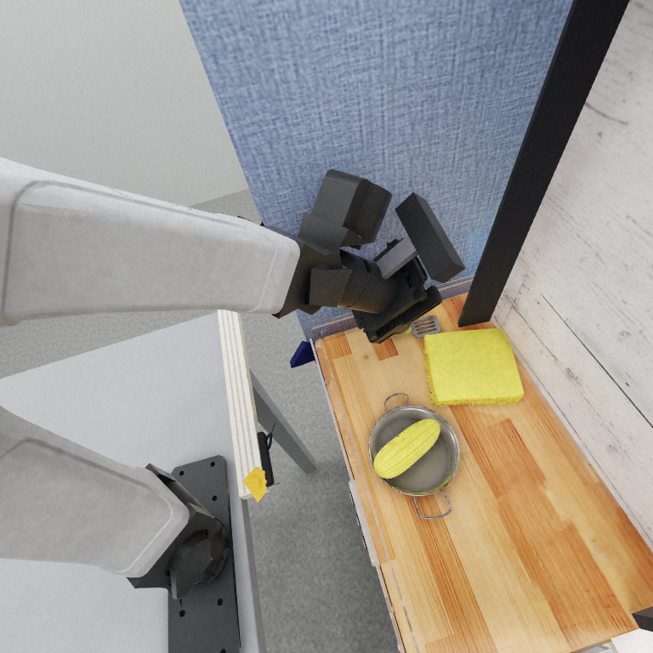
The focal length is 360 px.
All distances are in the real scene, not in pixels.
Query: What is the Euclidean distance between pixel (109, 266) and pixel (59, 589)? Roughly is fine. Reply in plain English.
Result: It comes to 46cm.
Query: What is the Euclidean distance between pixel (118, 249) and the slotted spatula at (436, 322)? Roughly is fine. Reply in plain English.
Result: It comes to 44cm.
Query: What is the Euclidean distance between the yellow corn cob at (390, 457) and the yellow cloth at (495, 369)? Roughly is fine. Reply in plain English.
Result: It comes to 19cm.
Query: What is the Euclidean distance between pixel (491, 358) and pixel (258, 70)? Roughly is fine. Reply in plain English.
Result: It comes to 41cm.
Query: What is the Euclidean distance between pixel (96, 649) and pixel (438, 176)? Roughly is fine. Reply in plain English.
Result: It comes to 62cm.
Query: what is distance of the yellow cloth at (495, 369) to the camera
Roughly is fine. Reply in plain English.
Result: The camera is 47cm from the yellow cloth at (495, 369).
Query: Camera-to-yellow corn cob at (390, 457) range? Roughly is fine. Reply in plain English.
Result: About 39cm from the camera.
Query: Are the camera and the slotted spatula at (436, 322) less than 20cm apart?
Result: No.
